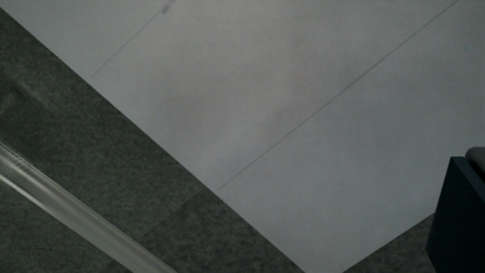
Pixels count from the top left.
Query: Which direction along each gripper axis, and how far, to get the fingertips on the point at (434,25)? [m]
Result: right 0.103 m, then down 0.017 m, then forward 0.163 m
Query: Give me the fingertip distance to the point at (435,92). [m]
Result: 0.203 m
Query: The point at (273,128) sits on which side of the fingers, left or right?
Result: right
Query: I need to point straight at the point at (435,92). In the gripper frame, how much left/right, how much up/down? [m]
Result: right 0.111 m, then down 0.054 m
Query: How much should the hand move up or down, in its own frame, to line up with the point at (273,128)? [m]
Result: down 0.073 m
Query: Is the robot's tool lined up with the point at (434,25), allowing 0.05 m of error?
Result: nope
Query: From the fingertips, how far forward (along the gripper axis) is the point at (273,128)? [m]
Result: 0.155 m
